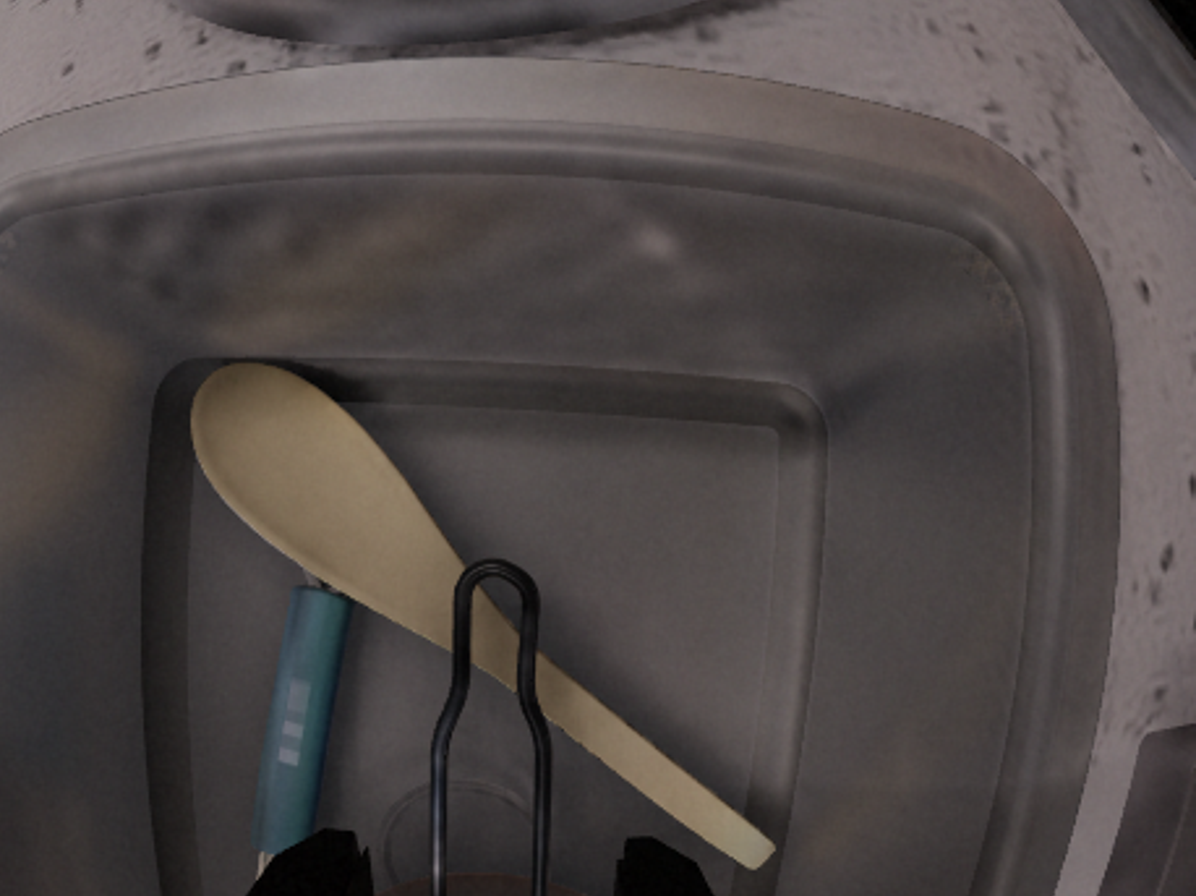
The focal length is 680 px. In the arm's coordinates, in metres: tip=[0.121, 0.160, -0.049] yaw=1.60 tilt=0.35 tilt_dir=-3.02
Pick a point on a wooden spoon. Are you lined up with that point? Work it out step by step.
Wooden spoon: at (359, 547)
Going straight down, the gripper lands at: (506, 766)
Gap right in the image ≈ -0.029 m
Gap up in the image ≈ 0.048 m
Image right, in the arm's axes = (cos(yaw), sin(yaw)) = (cos(1.60), sin(1.60)) = (-0.029, 1.000)
Image up, in the arm's axes = (-sin(yaw), cos(yaw)) = (-1.000, -0.029)
Move = gap right × image right + gap up × image up = -0.029 × (-0.029, 1.000) + 0.048 × (-1.000, -0.029) = (-0.047, -0.030) m
New position = tip + move = (0.121, 0.160) + (-0.047, -0.030) = (0.074, 0.130) m
Length of the move = √((-0.047)² + (-0.030)²) = 0.056 m
Lined up (within 0.02 m)? 0.056 ≥ 0.02, so no
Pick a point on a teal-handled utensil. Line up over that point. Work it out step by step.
Teal-handled utensil: at (278, 808)
Going straight down, the gripper lands at: (506, 766)
Gap right in the image ≈ -0.047 m
Gap up in the image ≈ -0.008 m
Image right, in the arm's axes = (cos(yaw), sin(yaw)) = (cos(1.60), sin(1.60)) = (-0.029, 1.000)
Image up, in the arm's axes = (-sin(yaw), cos(yaw)) = (-1.000, -0.029)
Move = gap right × image right + gap up × image up = -0.047 × (-0.029, 1.000) + (-0.008) × (-1.000, -0.029) = (0.009, -0.047) m
New position = tip + move = (0.121, 0.160) + (0.009, -0.047) = (0.130, 0.113) m
Length of the move = √(0.009² + (-0.047)²) = 0.048 m
Lined up to begin with (within 0.02 m)? 0.048 ≥ 0.02, so no
